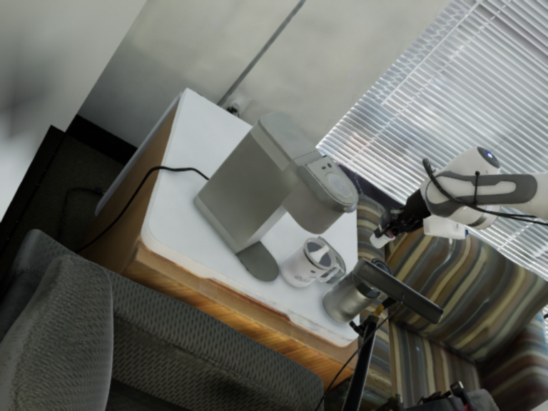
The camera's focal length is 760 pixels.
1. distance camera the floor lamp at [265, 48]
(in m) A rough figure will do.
2.1 m
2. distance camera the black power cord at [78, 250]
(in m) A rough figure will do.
2.2 m
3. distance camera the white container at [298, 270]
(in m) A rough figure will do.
1.8 m
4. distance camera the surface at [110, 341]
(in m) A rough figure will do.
1.4 m
